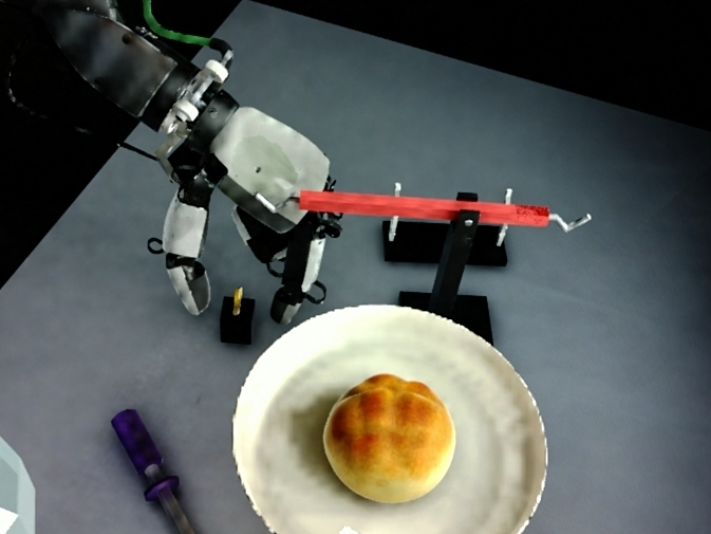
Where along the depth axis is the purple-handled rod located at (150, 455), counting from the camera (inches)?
23.3 in
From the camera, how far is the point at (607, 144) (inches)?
35.9 in
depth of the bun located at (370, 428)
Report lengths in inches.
19.8 in
